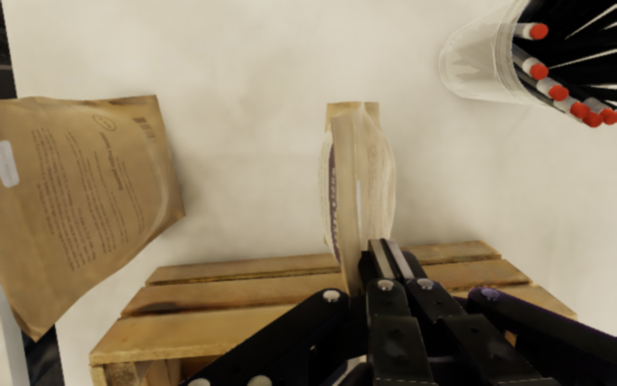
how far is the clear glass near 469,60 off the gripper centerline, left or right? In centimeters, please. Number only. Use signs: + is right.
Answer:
9.0
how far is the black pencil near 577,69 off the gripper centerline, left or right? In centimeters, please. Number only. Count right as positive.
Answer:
14.6
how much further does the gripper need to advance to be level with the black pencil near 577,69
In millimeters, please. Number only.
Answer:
106
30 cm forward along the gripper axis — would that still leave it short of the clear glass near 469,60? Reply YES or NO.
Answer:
NO
